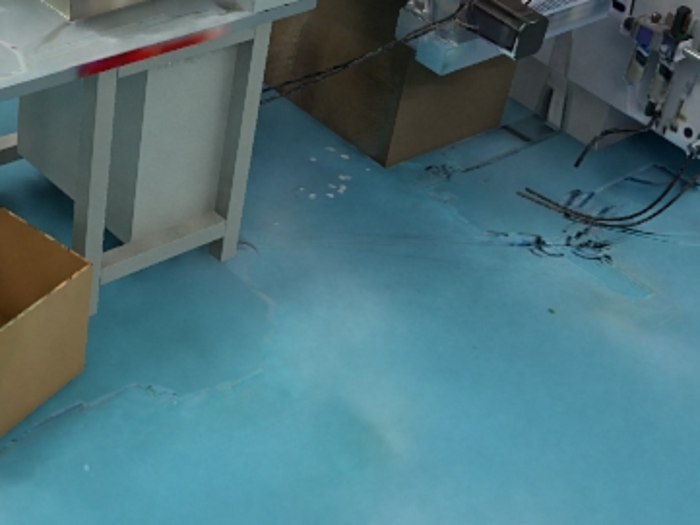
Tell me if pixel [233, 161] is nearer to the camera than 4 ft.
No
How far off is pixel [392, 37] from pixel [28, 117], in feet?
Close to 2.6 ft.
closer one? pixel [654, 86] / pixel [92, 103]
Pixel [92, 103] is closer.
